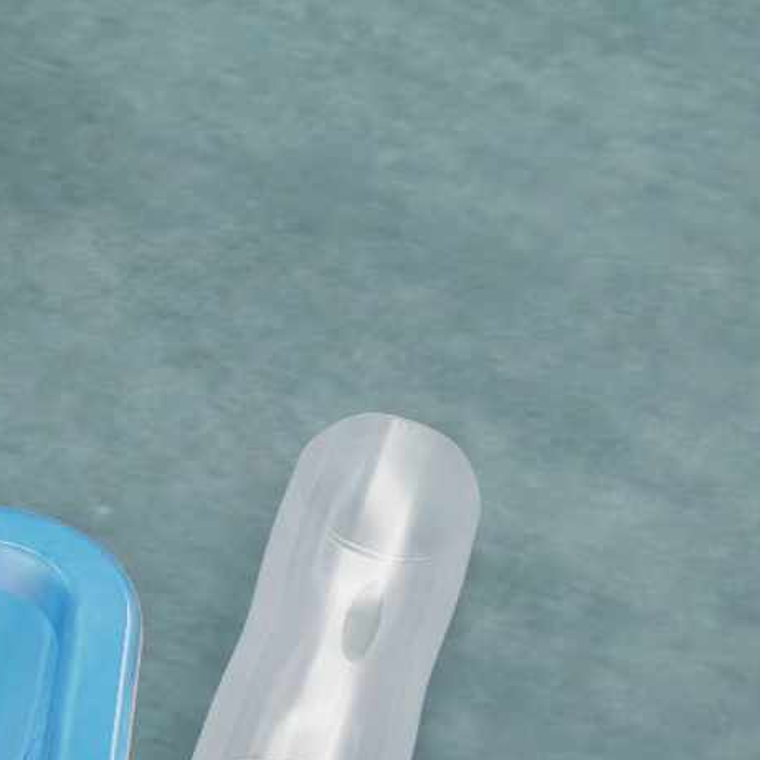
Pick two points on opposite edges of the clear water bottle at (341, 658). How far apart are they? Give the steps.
Physical size ≈ 5.0 cm
Endpoints: (243, 627), (426, 686)
Apparent size = √((426 − 243)² + (686 − 627)²) = 192 px
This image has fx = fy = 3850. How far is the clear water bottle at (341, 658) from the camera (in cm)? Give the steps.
Distance from the camera = focal length × physical size ÷ apparent size = 3850 × 5.0 ÷ 192 = 100.3 cm
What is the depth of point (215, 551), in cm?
108.9
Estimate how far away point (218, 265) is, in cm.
118.7
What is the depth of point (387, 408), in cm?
114.2
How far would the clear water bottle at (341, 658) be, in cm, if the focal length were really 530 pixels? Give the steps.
Distance from the camera = focal length × physical size ÷ apparent size = 530 × 5.0 ÷ 192 = 13.8 cm
